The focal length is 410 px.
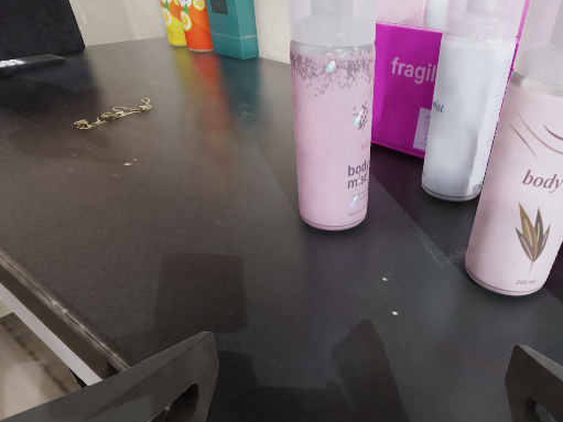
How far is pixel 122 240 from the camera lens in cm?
31.3

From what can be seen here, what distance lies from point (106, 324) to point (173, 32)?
2.556 ft

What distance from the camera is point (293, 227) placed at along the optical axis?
0.313m

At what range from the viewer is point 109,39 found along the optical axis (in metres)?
1.215

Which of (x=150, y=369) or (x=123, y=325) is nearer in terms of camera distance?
(x=150, y=369)

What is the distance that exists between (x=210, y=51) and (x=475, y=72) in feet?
2.218

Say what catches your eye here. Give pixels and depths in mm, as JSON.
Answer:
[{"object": "pink spray bottle", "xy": [318, 72], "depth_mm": 252}, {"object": "black rectangular panel", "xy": [1, 22], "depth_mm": 789}]

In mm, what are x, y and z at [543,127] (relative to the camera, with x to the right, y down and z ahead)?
(122, -38, 179)

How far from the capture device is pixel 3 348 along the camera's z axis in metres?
1.362

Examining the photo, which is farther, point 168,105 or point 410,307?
point 168,105

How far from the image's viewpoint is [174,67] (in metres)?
0.768

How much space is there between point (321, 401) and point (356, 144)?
16.3 centimetres

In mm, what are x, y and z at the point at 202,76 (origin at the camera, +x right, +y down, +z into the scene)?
(-109, -194, 716)

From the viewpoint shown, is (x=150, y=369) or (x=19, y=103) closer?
(x=150, y=369)

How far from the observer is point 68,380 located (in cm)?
122.3

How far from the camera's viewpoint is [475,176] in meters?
0.318

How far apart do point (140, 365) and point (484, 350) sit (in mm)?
174

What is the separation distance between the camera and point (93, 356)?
9.68 inches
